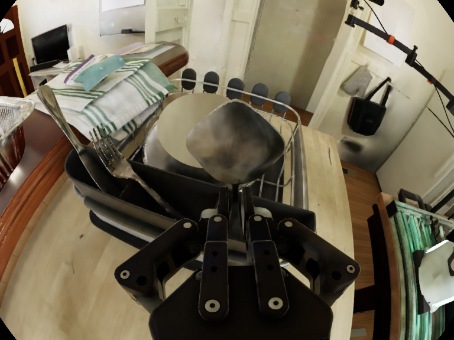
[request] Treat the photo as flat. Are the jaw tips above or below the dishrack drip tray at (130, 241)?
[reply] Above
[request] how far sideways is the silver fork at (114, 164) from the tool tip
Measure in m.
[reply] Left by 0.128 metres
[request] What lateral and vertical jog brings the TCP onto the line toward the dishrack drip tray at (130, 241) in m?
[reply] Left by 0.142 metres / down by 0.098 metres
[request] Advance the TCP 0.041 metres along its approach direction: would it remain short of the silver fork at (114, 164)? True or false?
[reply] False
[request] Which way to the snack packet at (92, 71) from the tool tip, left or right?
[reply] Left
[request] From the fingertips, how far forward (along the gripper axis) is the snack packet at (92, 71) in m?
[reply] 0.135 metres
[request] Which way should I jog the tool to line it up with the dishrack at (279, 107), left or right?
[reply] Right
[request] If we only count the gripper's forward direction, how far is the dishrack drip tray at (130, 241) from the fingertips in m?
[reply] 0.024 metres
